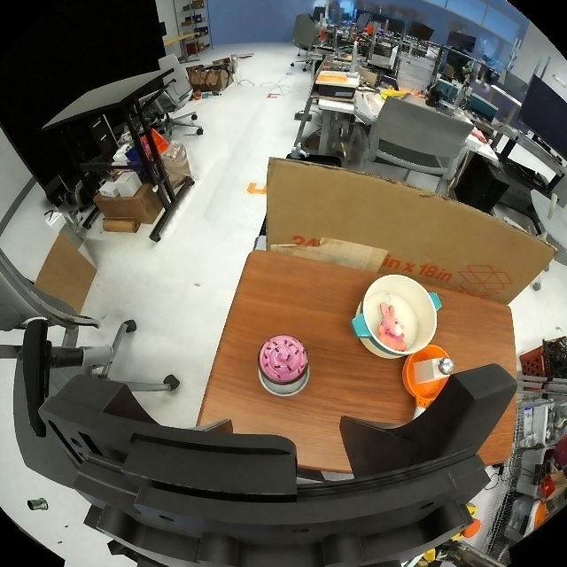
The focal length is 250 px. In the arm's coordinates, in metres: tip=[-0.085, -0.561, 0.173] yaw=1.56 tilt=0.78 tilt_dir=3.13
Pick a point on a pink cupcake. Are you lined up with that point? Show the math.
Pink cupcake: at (290, 363)
Spot straight below the gripper: (283, 410)
Gap right in the picture: about 0.005 m
Gap up in the picture: about 0.048 m
Picture right, in the arm's axes = (cos(yaw), sin(yaw)) = (cos(1.56), sin(1.56)) = (0.011, 1.000)
Picture up, in the arm's axes = (-sin(yaw), cos(yaw)) = (-1.000, 0.011)
Move = gap right * picture right + gap up * picture up = 0.005 * (0.011, 1.000) + 0.048 * (-1.000, 0.011) = (-0.048, 0.006) m
Target = tip + move = (-0.085, -0.561) + (-0.048, 0.006) = (-0.133, -0.555) m
Distance to move = sqrt((-0.048)^2 + 0.006^2) = 0.048 m
Lined up (within 0.02 m)? 0.048 >= 0.02, so no
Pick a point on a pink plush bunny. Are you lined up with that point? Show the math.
Pink plush bunny: at (391, 330)
Spot straight below the gripper: (283, 410)
Gap right in the picture: about 0.166 m
Gap up in the picture: about 0.106 m
Picture right, in the arm's axes = (cos(yaw), sin(yaw)) = (cos(1.56), sin(1.56)) = (0.011, 1.000)
Picture up, in the arm's axes = (-sin(yaw), cos(yaw)) = (-1.000, 0.011)
Move = gap right * picture right + gap up * picture up = 0.166 * (0.011, 1.000) + 0.106 * (-1.000, 0.011) = (-0.104, 0.167) m
Target = tip + move = (-0.085, -0.561) + (-0.104, 0.167) = (-0.189, -0.394) m
Distance to move = sqrt((-0.104)^2 + 0.167^2) = 0.197 m
Lined up (within 0.02 m)? 0.197 >= 0.02, so no
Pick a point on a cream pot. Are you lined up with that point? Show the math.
Cream pot: at (407, 309)
Spot straight below the gripper: (283, 410)
Gap right in the picture: about 0.221 m
Gap up in the picture: about 0.149 m
Picture right, in the arm's axes = (cos(yaw), sin(yaw)) = (cos(1.56), sin(1.56)) = (0.011, 1.000)
Picture up, in the arm's axes = (-sin(yaw), cos(yaw)) = (-1.000, 0.011)
Move = gap right * picture right + gap up * picture up = 0.221 * (0.011, 1.000) + 0.149 * (-1.000, 0.011) = (-0.147, 0.223) m
Target = tip + move = (-0.085, -0.561) + (-0.147, 0.223) = (-0.232, -0.338) m
Distance to move = sqrt((-0.147)^2 + 0.223^2) = 0.267 m
Lined up (within 0.02 m)? 0.267 >= 0.02, so no
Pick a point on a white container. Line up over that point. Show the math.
White container: at (435, 368)
Spot straight below the gripper: (283, 410)
Gap right in the picture: about 0.216 m
Gap up in the picture: about 0.036 m
Picture right, in the arm's axes = (cos(yaw), sin(yaw)) = (cos(1.56), sin(1.56)) = (0.011, 1.000)
Picture up, in the arm's axes = (-sin(yaw), cos(yaw)) = (-1.000, 0.011)
Move = gap right * picture right + gap up * picture up = 0.216 * (0.011, 1.000) + 0.036 * (-1.000, 0.011) = (-0.034, 0.216) m
Target = tip + move = (-0.085, -0.561) + (-0.034, 0.216) = (-0.119, -0.345) m
Distance to move = sqrt((-0.034)^2 + 0.216^2) = 0.219 m
Lined up before moving (within 0.02 m)? 0.219 >= 0.02, so no
